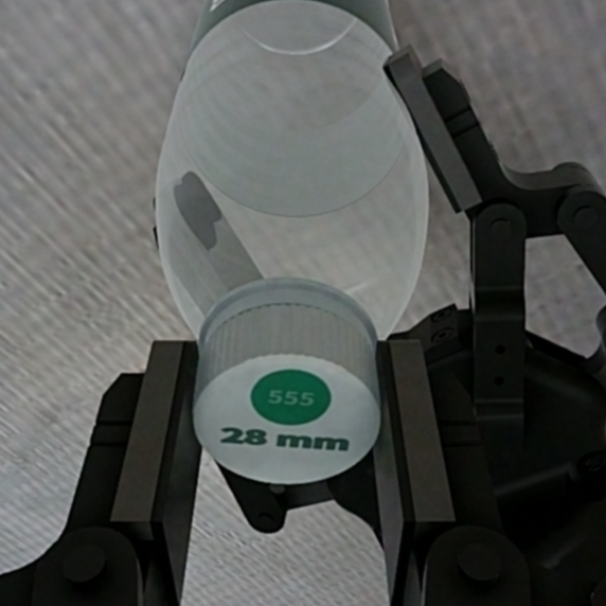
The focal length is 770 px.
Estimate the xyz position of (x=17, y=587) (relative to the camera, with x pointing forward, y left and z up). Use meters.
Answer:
(0.094, 0.035, -0.035)

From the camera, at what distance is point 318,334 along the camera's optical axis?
0.390ft

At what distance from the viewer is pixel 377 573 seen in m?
0.55

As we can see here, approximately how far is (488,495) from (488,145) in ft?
0.33

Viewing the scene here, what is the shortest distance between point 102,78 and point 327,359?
0.794 ft

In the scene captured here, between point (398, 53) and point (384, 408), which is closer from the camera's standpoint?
point (384, 408)

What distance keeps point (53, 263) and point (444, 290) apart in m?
0.19

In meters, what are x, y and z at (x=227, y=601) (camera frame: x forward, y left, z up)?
(0.571, 0.057, -0.224)

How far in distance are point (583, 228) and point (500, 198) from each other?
0.066ft

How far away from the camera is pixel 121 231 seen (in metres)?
0.36

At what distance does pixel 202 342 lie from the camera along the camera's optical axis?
0.14 m

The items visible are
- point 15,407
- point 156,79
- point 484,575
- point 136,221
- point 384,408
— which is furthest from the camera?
point 15,407

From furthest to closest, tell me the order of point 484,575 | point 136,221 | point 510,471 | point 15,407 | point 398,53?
point 15,407
point 136,221
point 510,471
point 398,53
point 484,575

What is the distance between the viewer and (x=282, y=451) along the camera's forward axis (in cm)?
12.6

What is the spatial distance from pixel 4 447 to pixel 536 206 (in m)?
0.38

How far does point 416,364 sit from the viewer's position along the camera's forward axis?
4.68 inches

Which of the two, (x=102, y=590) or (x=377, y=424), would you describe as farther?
(x=377, y=424)

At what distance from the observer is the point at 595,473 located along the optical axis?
0.21 metres

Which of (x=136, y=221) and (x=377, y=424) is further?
(x=136, y=221)

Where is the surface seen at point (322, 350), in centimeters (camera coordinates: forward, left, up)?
(11.6, -0.3, -0.7)

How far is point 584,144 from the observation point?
0.34 meters

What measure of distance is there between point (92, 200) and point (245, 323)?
9.99 inches

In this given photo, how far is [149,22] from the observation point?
304mm
